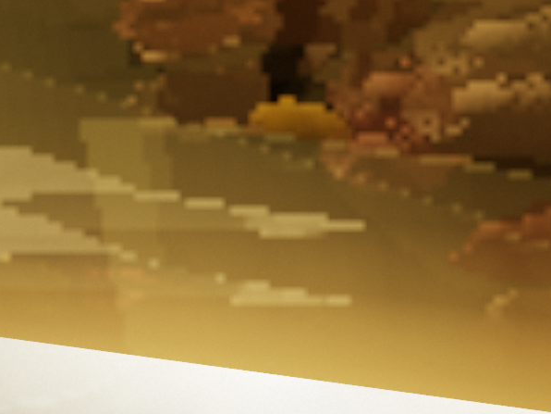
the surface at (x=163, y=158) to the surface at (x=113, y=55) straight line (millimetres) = 27
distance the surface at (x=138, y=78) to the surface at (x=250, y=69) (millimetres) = 27
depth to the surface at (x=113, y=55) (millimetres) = 365
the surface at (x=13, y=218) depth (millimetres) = 400
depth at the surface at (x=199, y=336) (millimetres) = 402
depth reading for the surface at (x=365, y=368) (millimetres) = 390
